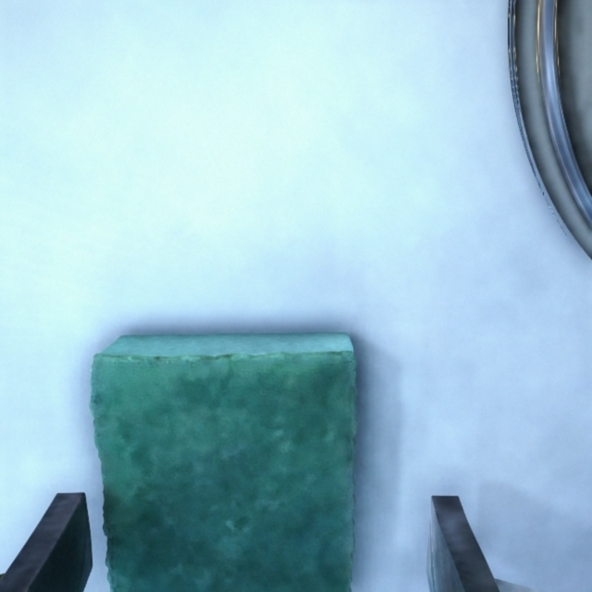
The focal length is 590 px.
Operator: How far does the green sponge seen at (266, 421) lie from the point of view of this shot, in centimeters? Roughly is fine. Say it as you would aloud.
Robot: fourteen centimetres
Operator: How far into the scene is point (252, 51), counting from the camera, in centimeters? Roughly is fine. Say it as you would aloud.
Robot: thirteen centimetres
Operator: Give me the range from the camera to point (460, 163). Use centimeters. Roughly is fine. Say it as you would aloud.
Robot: fourteen centimetres
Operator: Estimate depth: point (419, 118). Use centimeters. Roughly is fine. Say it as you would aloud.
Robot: fourteen centimetres
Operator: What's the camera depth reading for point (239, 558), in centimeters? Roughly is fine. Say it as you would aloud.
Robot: fifteen centimetres
